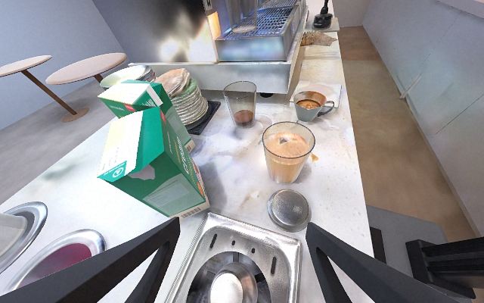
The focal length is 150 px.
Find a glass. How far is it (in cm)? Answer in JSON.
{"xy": [239, 101], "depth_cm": 32.0}
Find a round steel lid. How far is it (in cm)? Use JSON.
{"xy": [298, 213], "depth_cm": 23.0}
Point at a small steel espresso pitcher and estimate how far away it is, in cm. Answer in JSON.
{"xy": [307, 106], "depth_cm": 36.9}
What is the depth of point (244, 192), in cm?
27.8
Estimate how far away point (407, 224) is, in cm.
75.7
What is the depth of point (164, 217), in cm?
26.8
